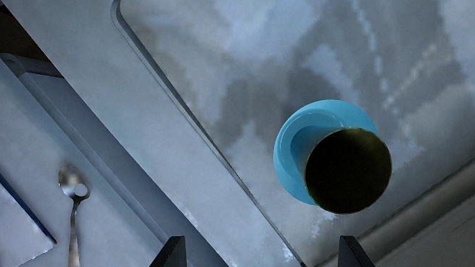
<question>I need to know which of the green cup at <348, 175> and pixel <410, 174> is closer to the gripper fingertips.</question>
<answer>The green cup at <348, 175>, it's closer.</answer>
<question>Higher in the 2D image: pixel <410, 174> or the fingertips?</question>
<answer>In the 2D image, pixel <410, 174> appears higher than the fingertips.</answer>
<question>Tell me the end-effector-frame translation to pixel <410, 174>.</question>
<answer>The TCP reaches pixel <410, 174> after a tool-frame translation of 21.5 centimeters to the right, 2.2 centimeters down and 17.7 centimeters forward.</answer>
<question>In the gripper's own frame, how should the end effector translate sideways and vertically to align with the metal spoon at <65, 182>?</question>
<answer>The gripper should go 23.7 centimeters to the left and 1.6 centimeters down.</answer>
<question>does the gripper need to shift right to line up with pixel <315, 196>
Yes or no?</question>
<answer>yes</answer>
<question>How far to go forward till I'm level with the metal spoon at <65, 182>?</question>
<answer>Something like 13.0 centimeters.</answer>
